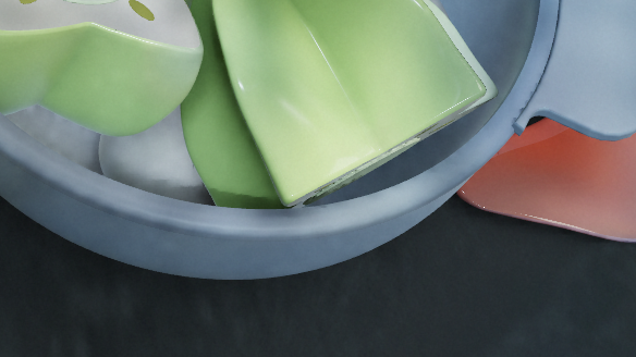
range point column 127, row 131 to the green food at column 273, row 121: 4.0 cm
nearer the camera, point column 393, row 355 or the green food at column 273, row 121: the green food at column 273, row 121
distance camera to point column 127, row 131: 24.3 cm
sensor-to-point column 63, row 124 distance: 26.5 cm
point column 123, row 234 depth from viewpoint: 21.8 cm
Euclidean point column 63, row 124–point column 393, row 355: 7.7 cm
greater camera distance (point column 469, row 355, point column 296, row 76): point column 469, row 355
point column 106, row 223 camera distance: 21.7 cm
